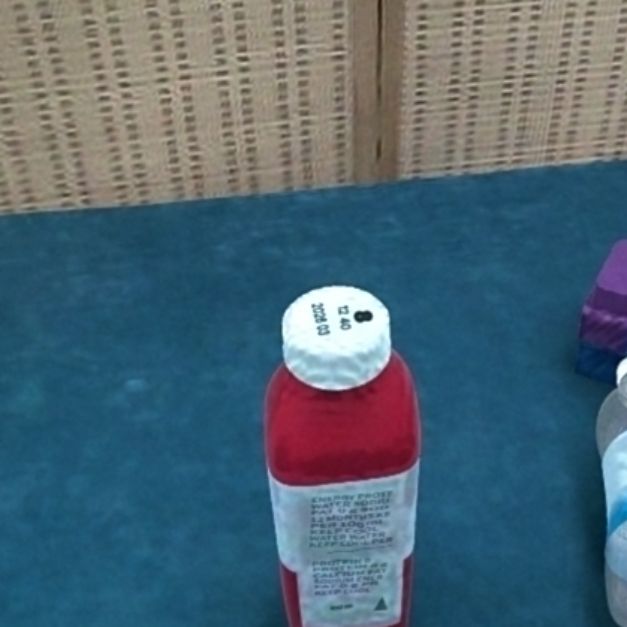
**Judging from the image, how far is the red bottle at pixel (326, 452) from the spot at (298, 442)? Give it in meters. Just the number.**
0.011

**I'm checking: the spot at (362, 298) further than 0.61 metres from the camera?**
no

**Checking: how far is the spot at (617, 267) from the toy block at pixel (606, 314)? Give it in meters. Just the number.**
0.032

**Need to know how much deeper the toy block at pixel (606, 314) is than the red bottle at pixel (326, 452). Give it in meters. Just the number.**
0.197

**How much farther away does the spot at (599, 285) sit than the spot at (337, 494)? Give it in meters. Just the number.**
0.181

